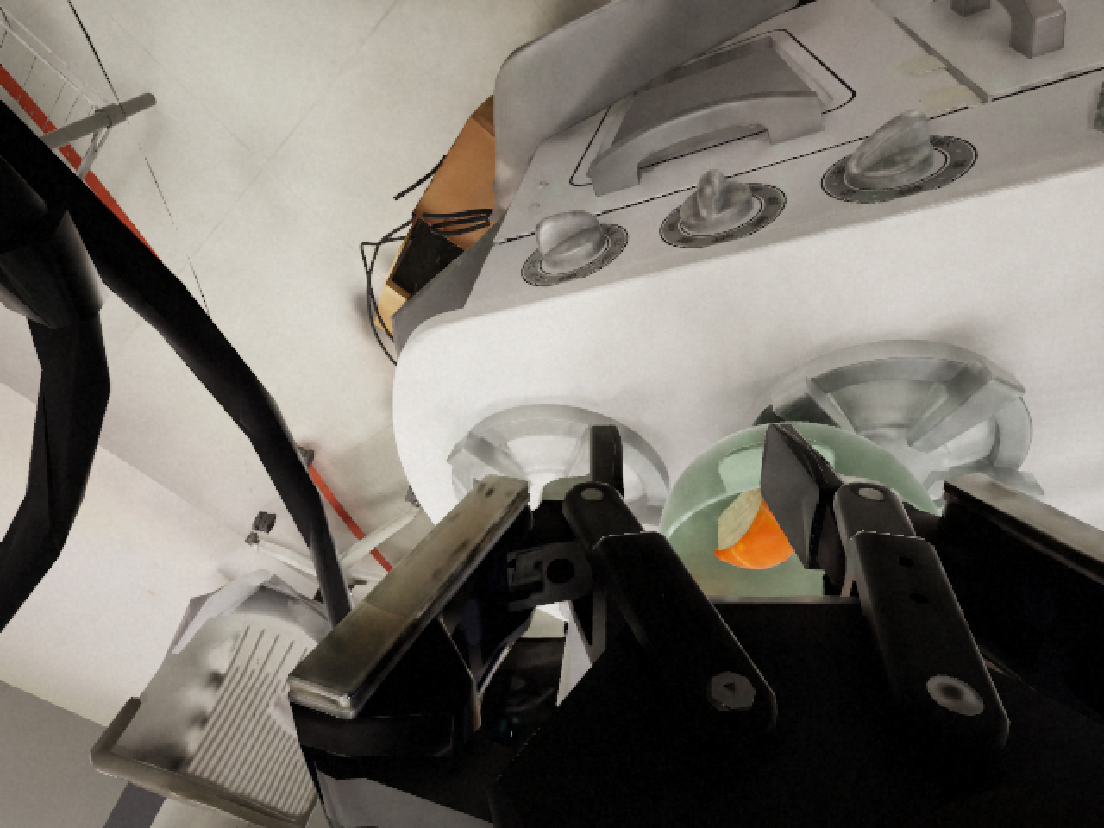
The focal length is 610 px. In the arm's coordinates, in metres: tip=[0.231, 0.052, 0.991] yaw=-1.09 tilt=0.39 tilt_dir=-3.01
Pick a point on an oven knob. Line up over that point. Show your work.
Oven knob: at (908, 157)
Spot straight below the gripper: above the picture
Offset right in the picture ≈ 0.087 m
Offset up in the picture ≈ 0.026 m (measured in the arm's xy plane; from this camera angle, the point appears below the landing spot)
Picture right, in the arm's axes = (cos(yaw), sin(yaw)) = (cos(-1.09), sin(-1.09)) = (0.462, -0.887)
Picture up, in the arm's axes = (-sin(yaw), cos(yaw)) = (0.887, 0.462)
Move = offset right * picture right + offset up * picture up = 0.087 * (0.462, -0.887) + 0.026 * (0.887, 0.462) = (0.063, -0.065) m
Target = tip + move = (0.231, 0.052) + (0.063, -0.065) = (0.294, -0.013) m
Length of the move = sqrt(0.063^2 + (-0.065)^2) = 0.091 m
Already lined up (within 0.02 m)? 0.091 >= 0.02, so no
